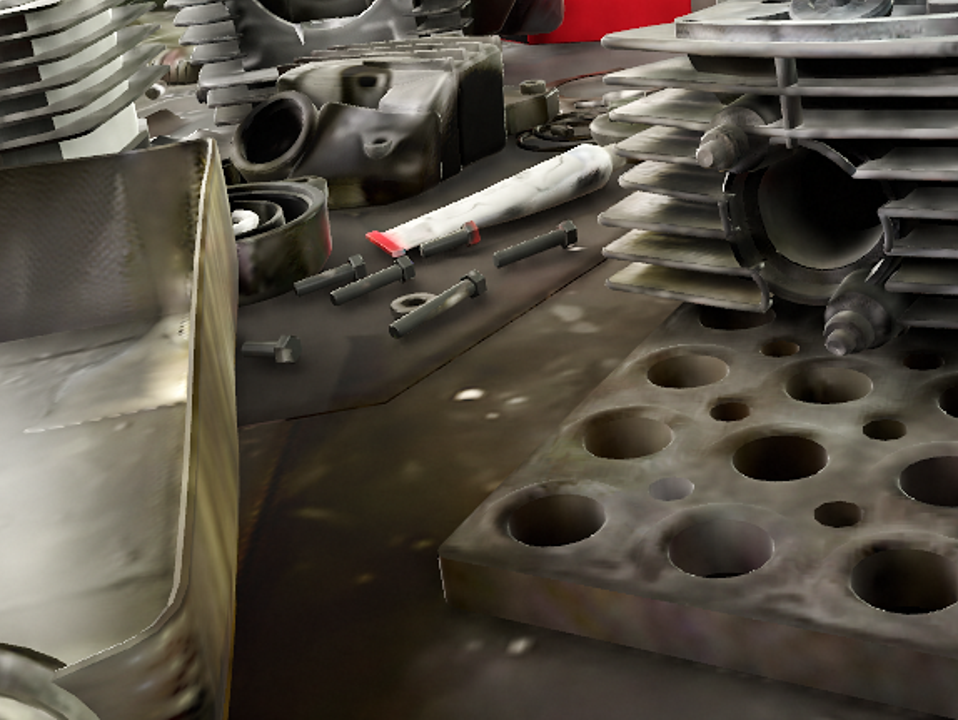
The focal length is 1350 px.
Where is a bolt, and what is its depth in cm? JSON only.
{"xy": [569, 238], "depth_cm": 44.6}
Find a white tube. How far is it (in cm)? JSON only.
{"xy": [563, 172], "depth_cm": 48.9}
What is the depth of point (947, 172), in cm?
28.8
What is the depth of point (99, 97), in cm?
48.9
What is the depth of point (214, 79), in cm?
66.5
